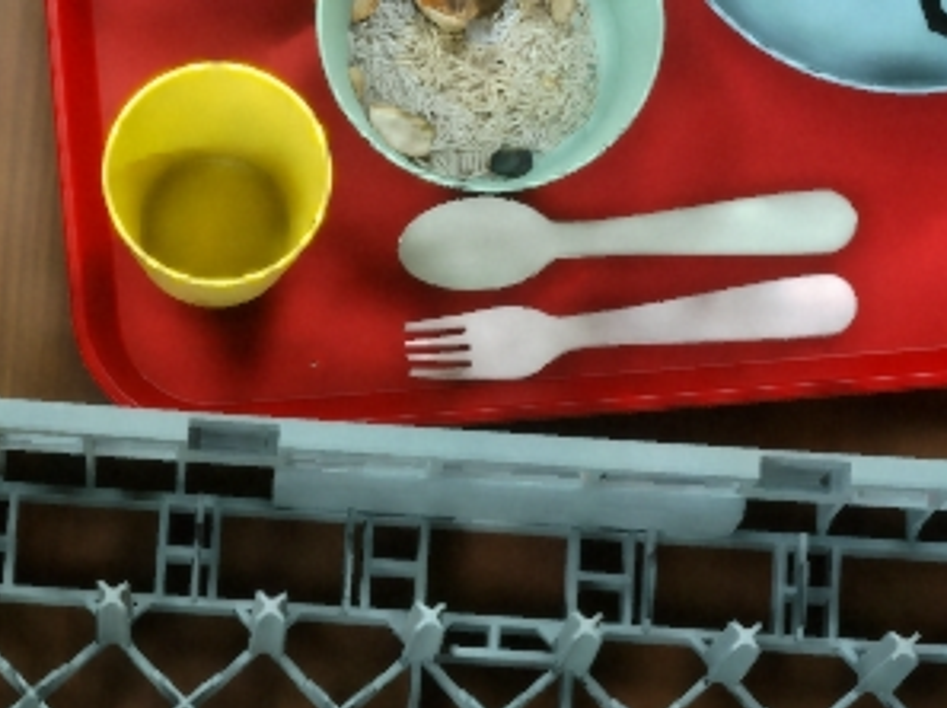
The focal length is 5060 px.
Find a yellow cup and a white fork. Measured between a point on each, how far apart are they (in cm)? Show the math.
Yellow cup: pixel (240, 177), depth ≈ 177.4 cm
White fork: pixel (792, 304), depth ≈ 176.8 cm
Offset in the image plane ≈ 19.8 cm
Depth offset = 177.4 − 176.8 = 0.6 cm
Straight-line distance = √(offset in the image plane² + depth offset²) = √(19.8² + 0.6²) = 19.8 cm
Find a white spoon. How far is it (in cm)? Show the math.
Location: (789, 224)
Edges: (399, 245), (851, 236)
Size in the image = √((851 − 399)² + (245 − 236)²) = 452 px
True size ≈ 15.8 cm
Distance from the camera = focal length × true size / size in the image = 5060 × 15.8 / 452 = 176.9 cm
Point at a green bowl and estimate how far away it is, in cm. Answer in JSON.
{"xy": [632, 65], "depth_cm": 176.0}
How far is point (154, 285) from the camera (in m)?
1.772
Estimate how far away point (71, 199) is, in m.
1.760
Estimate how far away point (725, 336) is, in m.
1.766
